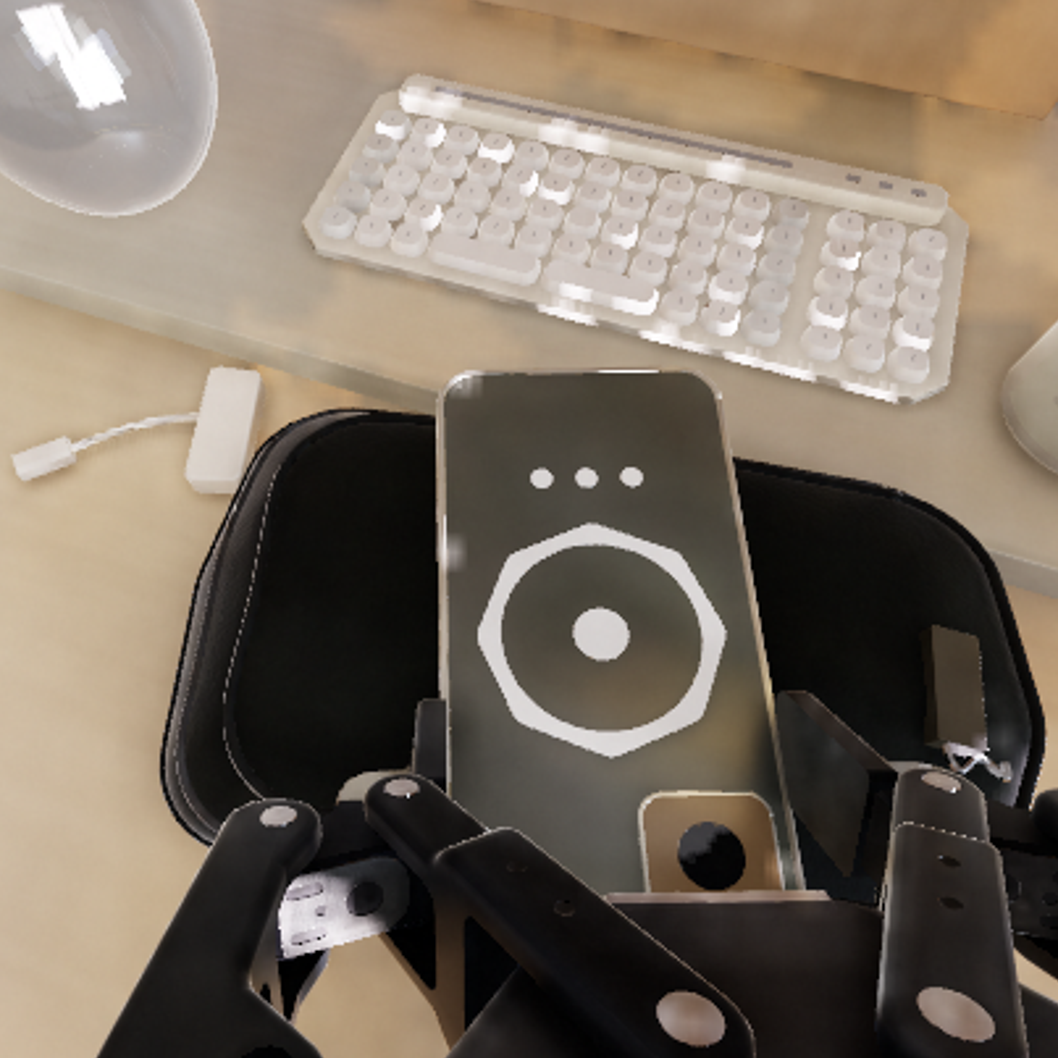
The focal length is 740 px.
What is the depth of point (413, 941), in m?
0.117
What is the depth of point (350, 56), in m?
0.384
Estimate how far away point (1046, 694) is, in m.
0.266
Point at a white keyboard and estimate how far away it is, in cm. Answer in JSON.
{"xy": [815, 279], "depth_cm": 31.4}
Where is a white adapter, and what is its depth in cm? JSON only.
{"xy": [208, 471], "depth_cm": 29.3}
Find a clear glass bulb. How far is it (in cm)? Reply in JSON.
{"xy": [17, 56], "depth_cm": 26.3}
